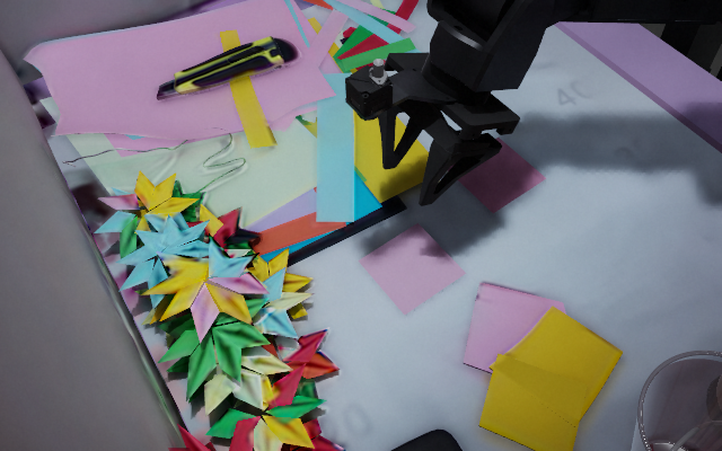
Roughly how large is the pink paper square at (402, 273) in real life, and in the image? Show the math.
Actual size ≈ 7.1 cm
Endpoints: (381, 288), (441, 247)
Size in pixels = sqrt((441 - 381)^2 + (288 - 247)^2) = 73 px
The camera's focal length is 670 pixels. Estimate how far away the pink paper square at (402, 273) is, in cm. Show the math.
Depth = focal length * actual size / size in pixels = 670 * 7.1 / 73 = 65.2 cm
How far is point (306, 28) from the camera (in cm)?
83.1
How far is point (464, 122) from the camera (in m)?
0.487
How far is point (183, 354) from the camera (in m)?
0.549
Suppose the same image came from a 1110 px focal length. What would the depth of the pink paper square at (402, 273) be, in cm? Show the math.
Depth = focal length * actual size / size in pixels = 1110 * 7.1 / 73 = 108.0 cm
